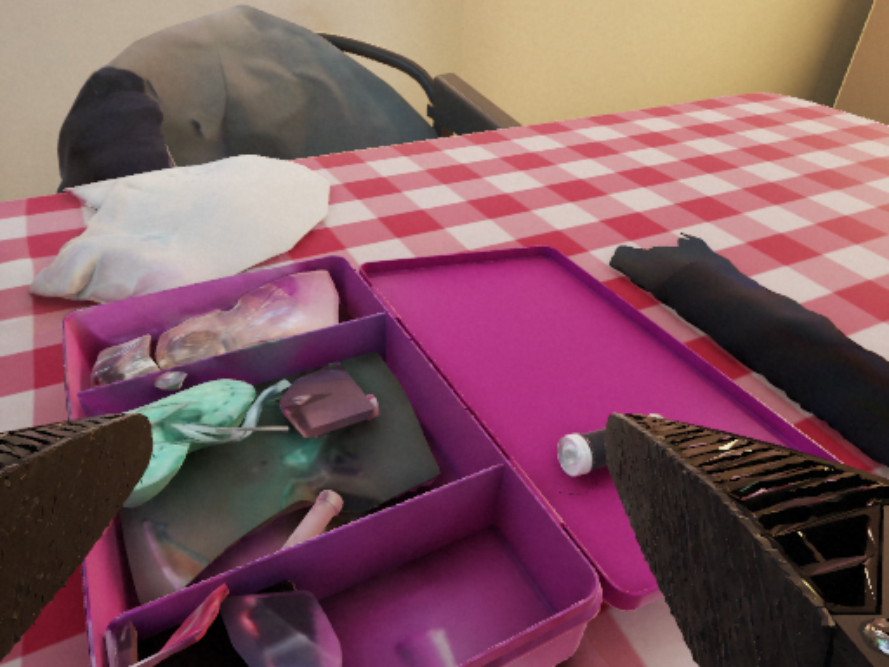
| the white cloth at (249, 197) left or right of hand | left |
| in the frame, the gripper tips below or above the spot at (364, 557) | above |
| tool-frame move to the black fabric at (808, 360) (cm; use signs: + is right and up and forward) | (+24.1, -7.0, +23.5) |
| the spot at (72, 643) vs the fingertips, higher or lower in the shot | lower |
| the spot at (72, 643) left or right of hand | left |
